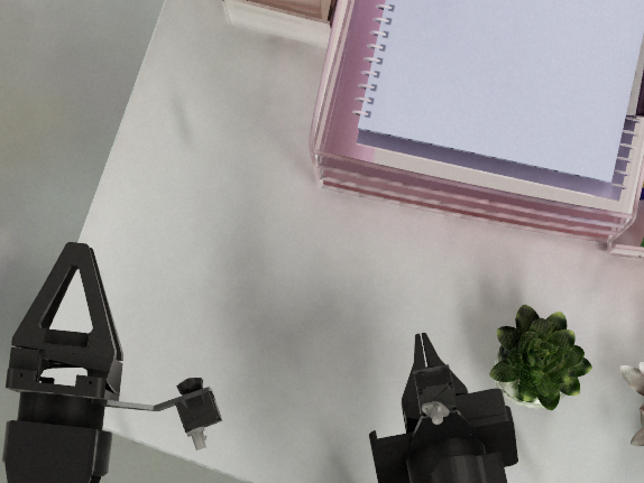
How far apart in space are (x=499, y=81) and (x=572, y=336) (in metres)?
0.254

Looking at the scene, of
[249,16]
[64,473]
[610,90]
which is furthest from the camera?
[249,16]

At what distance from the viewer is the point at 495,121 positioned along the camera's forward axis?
85.90 inches

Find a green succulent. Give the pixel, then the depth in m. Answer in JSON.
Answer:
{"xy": [534, 365], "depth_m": 2.360}

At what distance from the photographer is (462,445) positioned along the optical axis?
2218 mm

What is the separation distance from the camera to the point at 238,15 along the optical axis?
7.860 feet

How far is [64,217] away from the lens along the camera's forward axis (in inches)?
125.70

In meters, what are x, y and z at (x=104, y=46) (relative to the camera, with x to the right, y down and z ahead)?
(-0.221, -0.198, 3.208)

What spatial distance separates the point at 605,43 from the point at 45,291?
1.408 feet

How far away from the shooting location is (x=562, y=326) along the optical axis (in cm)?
236.0

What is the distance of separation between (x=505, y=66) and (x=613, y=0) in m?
0.088

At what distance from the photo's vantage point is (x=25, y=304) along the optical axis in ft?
10.452

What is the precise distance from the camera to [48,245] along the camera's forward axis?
10.468 ft

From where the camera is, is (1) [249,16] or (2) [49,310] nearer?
(2) [49,310]

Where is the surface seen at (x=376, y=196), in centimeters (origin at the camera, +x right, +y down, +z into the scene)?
(4.2, -3.5, 243.1)

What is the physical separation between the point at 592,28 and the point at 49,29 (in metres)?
1.127

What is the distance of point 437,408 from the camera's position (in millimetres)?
2155

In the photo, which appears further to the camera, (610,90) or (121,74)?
(121,74)

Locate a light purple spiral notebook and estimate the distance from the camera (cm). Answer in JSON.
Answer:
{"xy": [517, 2], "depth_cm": 218.9}
